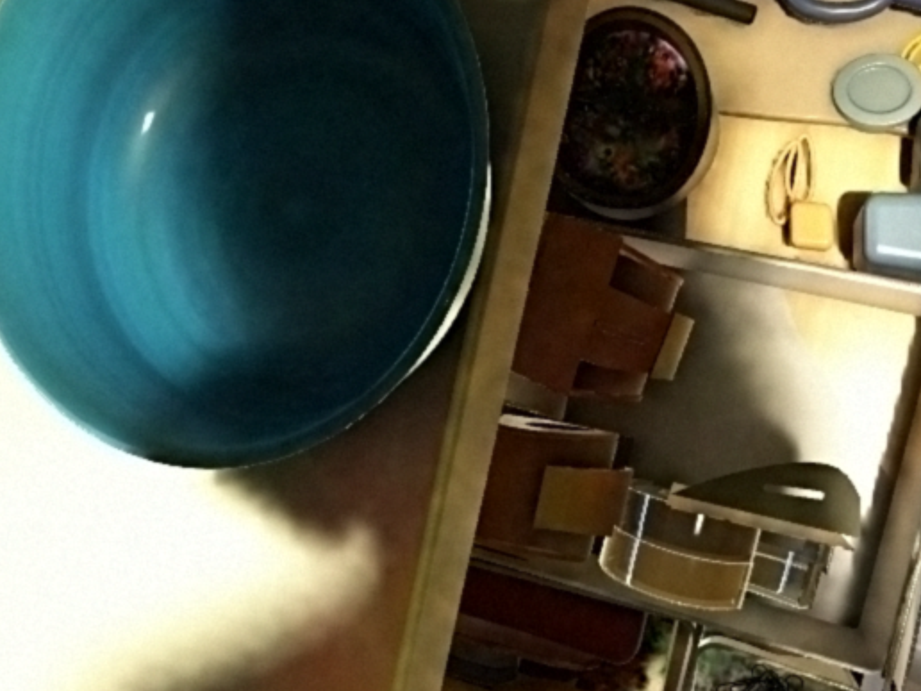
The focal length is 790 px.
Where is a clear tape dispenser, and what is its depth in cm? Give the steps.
Location: (725, 531)
Opposite edges: (628, 490), (860, 523)
Size in the image = √((860 - 628)² + (523 - 490)²) = 234 px
Actual size ≈ 9.3 cm
Distance from the camera = focal length × actual size / size in the image = 790 × 9.3 / 234 = 31.4 cm
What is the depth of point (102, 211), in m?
0.191
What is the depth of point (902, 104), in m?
0.330
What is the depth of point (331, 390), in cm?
18.3
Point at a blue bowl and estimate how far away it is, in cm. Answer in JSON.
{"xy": [188, 143], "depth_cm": 19.3}
